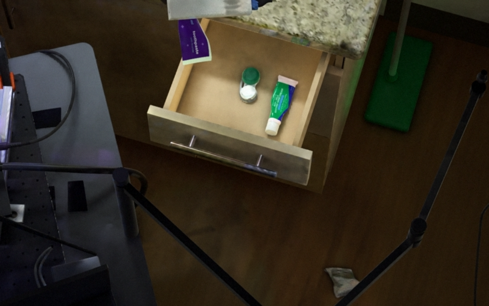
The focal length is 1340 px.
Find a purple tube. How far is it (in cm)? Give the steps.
Pixel: (193, 34)
Endpoints: (180, 42), (207, 38)
Size in pixels = sqrt((207 - 180)^2 + (42 - 38)^2) = 27 px
Physical size: about 4.7 cm
Depth = focal length * physical size / size in pixels = 1340 * 4.7 / 27 = 233.3 cm
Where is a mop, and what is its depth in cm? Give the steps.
Pixel: (395, 106)
Endpoints: (382, 58), (425, 71)
Size in pixels = sqrt((425 - 382)^2 + (71 - 58)^2) = 45 px
Physical size: about 11.0 cm
Depth = focal length * physical size / size in pixels = 1340 * 11.0 / 45 = 327.6 cm
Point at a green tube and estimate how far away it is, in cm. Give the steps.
Pixel: (281, 95)
Endpoints: (271, 97), (289, 104)
Size in pixels = sqrt((289 - 271)^2 + (104 - 97)^2) = 19 px
Physical size: about 3.6 cm
Depth = focal length * physical size / size in pixels = 1340 * 3.6 / 19 = 253.9 cm
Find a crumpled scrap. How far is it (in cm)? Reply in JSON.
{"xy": [341, 283], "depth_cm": 304.0}
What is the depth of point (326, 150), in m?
2.84
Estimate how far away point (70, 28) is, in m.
2.69
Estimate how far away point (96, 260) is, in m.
2.20
